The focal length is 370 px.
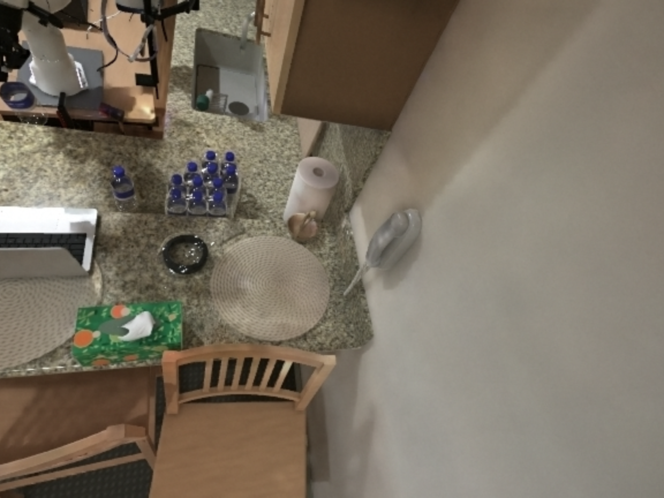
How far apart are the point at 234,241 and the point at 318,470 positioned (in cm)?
107.2

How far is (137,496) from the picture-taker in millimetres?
1614

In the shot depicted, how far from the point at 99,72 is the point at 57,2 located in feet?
1.205

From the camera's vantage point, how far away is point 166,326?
0.962 m

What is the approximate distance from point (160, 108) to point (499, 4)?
8.890 ft

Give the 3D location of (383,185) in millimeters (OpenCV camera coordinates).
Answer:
(152, -186, 1078)

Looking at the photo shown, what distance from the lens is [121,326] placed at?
0.930 meters

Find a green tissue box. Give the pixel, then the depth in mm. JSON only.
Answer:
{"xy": [98, 339], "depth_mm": 906}

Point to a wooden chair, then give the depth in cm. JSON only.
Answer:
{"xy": [229, 461], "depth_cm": 118.3}

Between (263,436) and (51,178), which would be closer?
(263,436)

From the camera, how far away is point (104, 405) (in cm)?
117.5

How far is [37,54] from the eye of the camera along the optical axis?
140.8 centimetres

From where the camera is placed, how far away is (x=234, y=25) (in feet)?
7.000

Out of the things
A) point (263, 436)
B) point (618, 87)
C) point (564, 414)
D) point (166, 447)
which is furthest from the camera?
point (263, 436)

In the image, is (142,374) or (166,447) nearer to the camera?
(166,447)

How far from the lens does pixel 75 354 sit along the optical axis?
884mm

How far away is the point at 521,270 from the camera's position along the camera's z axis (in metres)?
0.586

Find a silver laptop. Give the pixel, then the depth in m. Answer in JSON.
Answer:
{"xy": [45, 246], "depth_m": 1.072}

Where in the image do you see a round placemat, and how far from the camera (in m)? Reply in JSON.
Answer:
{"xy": [285, 291], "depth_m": 1.215}

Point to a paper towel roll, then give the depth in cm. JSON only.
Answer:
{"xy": [311, 180], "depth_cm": 127.9}

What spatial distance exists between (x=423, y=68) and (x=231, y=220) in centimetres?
78.1

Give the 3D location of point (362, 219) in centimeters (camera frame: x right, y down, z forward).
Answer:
(10.3, -9.6, 121.8)
